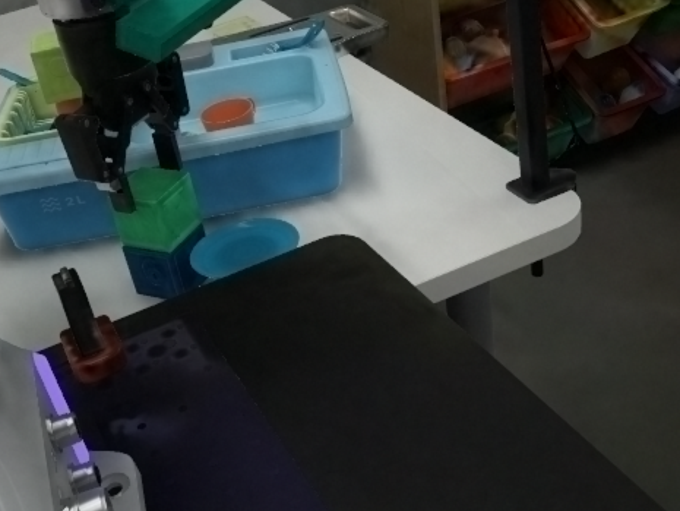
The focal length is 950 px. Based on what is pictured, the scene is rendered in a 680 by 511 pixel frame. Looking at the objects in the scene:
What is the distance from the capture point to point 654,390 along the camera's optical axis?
1.610 meters

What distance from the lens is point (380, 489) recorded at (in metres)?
0.492

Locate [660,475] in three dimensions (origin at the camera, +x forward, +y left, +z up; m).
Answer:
(1.457, -0.485, -0.333)

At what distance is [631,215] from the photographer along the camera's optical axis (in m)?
2.057

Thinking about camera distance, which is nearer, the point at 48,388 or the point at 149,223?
the point at 48,388

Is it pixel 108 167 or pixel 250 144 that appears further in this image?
pixel 250 144

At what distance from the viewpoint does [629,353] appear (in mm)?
1694

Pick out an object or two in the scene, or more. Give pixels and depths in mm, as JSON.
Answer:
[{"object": "green block", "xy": [160, 227], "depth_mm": 815}]

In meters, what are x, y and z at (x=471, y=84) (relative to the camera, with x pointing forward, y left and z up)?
(1.920, -0.264, 0.344)

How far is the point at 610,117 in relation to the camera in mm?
2106

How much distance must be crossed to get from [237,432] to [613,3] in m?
1.833

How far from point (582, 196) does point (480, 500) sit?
1755mm

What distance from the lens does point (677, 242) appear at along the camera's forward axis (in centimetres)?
195.3

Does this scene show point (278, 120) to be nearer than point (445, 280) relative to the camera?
No

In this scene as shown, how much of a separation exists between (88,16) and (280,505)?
0.415 metres

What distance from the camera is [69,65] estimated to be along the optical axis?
2.451 feet

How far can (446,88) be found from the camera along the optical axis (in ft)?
6.245

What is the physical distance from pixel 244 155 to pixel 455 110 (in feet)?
4.409
